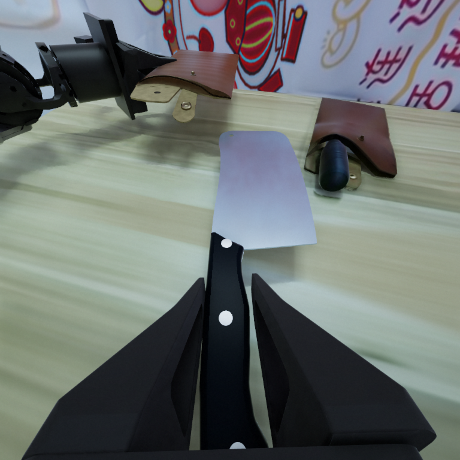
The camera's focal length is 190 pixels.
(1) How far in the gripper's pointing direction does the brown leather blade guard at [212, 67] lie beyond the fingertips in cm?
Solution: 26.6
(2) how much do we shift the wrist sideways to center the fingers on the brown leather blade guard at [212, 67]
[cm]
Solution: 1.9 to the left
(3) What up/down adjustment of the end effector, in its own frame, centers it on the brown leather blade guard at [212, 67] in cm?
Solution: 16.2 up
